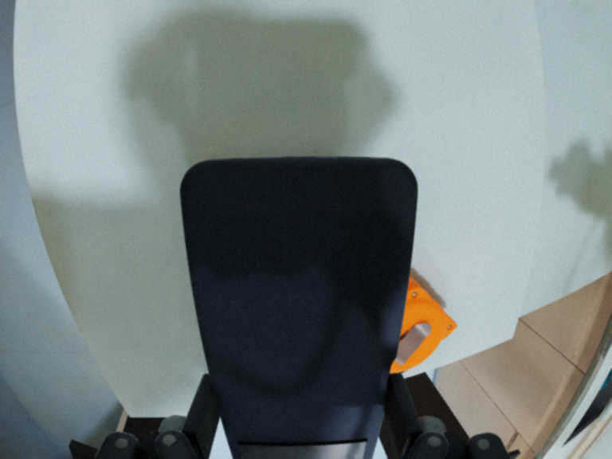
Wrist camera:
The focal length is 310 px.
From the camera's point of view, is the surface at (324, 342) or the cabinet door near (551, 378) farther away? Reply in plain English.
The cabinet door near (551, 378) is further.
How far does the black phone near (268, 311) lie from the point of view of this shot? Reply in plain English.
The camera is 109 mm from the black phone near (268, 311).
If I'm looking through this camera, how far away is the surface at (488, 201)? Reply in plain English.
I'd say 213 mm.
